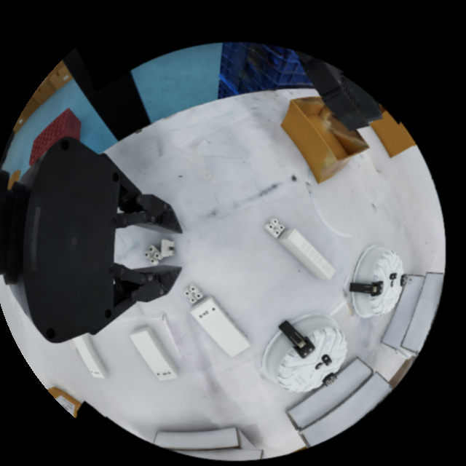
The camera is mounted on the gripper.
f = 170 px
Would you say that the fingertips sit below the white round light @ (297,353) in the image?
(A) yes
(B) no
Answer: (B)
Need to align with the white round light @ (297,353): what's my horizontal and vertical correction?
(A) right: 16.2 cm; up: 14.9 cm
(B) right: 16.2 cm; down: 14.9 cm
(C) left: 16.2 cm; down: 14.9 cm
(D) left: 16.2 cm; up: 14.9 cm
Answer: (B)
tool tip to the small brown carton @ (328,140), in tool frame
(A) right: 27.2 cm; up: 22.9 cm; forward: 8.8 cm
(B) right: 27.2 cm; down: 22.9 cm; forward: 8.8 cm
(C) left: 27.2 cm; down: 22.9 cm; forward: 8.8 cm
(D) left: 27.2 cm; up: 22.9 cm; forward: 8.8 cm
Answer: (A)
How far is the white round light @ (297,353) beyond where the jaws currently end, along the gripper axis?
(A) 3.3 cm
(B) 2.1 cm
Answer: (B)
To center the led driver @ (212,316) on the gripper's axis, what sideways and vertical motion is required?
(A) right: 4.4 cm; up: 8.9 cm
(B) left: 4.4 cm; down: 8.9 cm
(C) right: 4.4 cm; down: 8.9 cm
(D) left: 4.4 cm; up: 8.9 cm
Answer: (C)
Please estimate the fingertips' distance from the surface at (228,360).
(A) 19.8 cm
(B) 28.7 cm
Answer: (A)
